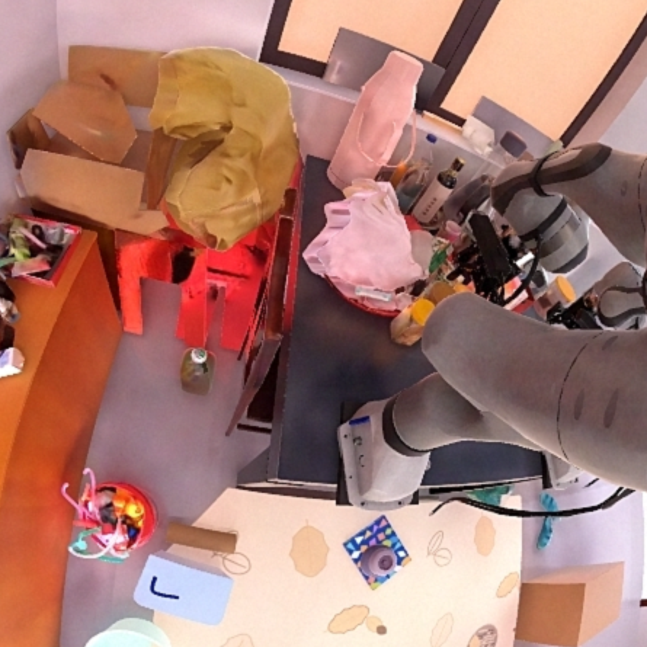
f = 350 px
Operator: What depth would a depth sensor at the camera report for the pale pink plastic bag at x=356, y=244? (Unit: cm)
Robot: 75.4
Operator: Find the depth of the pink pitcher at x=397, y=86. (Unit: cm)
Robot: 72.2
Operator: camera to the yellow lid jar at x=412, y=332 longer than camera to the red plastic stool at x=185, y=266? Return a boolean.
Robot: False
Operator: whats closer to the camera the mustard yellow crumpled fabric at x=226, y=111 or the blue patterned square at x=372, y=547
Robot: mustard yellow crumpled fabric
